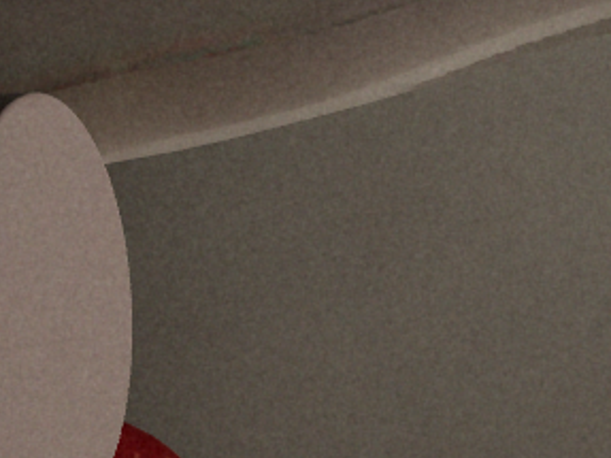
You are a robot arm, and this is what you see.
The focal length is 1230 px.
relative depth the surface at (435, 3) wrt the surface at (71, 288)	2.7 inches
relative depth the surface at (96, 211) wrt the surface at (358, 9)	-2.2 inches
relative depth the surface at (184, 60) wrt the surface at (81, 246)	2.6 inches
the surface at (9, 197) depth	5.5 inches
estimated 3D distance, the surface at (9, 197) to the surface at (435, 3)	4.3 inches
